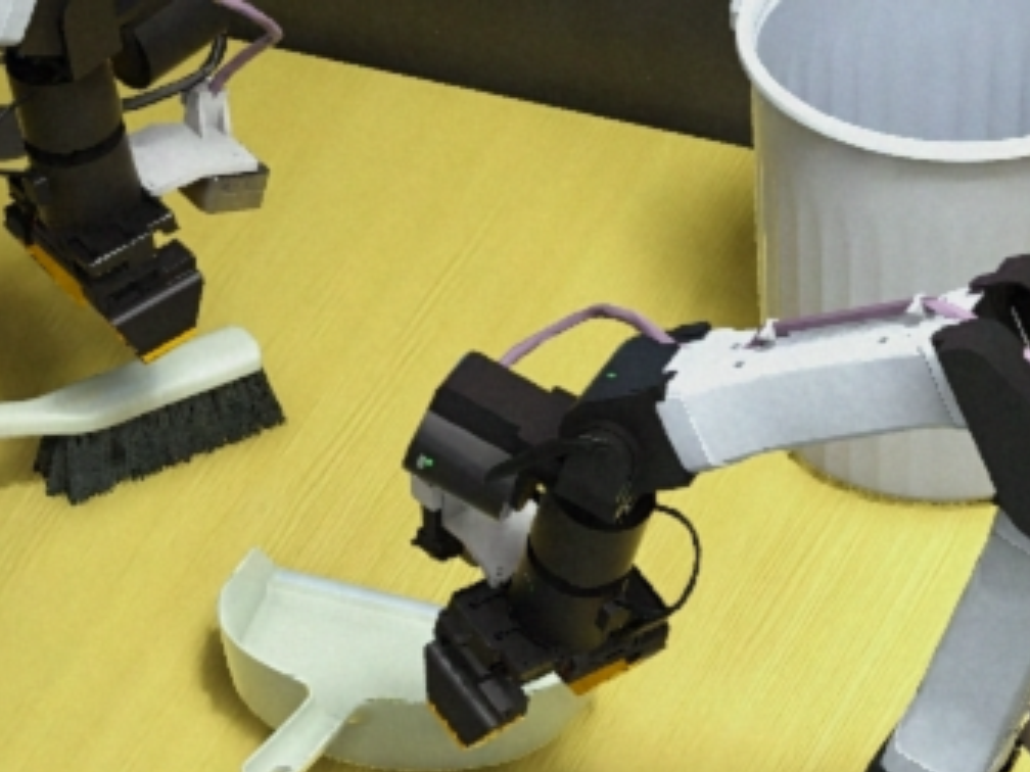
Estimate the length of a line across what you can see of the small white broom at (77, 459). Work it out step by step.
Real size ≈ 6.7 cm
Edge pixels: (61, 389), (88, 501)
Size in the image = sqrt((88 - 61)^2 + (501 - 389)^2) = 115 px
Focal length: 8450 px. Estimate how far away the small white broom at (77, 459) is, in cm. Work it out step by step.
Depth = focal length * real size / size in the image = 8450 * 6.7 / 115 = 492.3 cm
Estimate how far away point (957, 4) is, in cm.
481.7
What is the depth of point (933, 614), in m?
4.71
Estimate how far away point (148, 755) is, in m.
4.60
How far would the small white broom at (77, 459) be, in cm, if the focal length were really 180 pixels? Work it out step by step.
Depth = focal length * real size / size in the image = 180 * 6.7 / 115 = 10.5 cm
